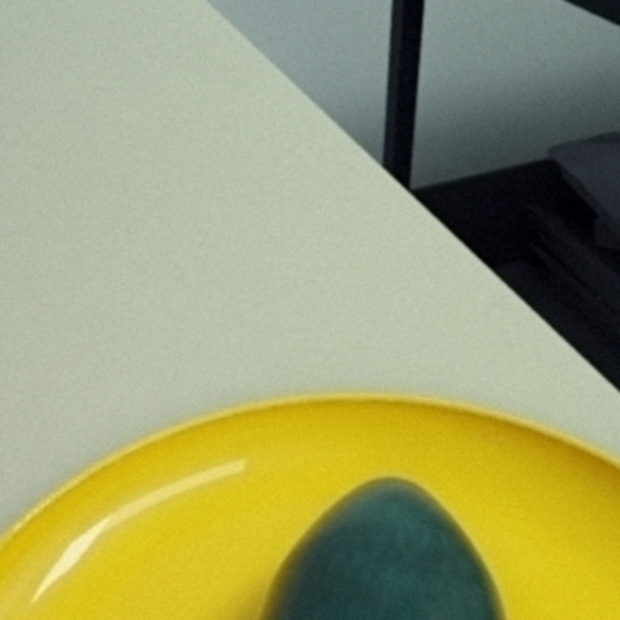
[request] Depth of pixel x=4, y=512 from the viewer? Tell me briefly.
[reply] Around 24.3 cm.
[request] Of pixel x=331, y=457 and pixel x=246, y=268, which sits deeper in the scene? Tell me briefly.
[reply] Looks like pixel x=246, y=268.
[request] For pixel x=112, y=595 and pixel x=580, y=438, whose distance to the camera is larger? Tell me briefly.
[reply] Pixel x=580, y=438 lies farther out.
